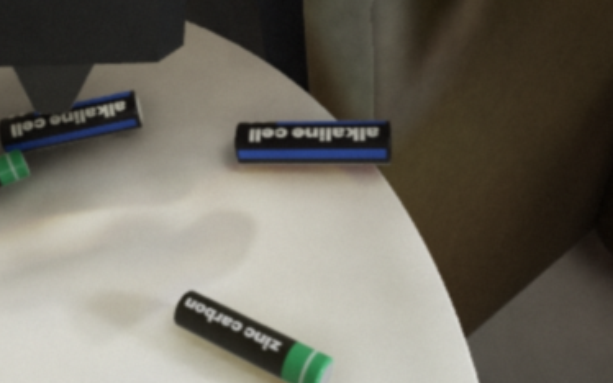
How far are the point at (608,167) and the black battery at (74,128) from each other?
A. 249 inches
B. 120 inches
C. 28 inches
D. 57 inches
C
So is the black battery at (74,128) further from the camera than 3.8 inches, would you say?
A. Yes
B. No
A
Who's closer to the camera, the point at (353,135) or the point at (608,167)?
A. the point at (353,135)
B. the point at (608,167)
A
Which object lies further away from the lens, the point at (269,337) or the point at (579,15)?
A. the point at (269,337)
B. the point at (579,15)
B
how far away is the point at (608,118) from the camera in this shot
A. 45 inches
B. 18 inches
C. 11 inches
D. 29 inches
D
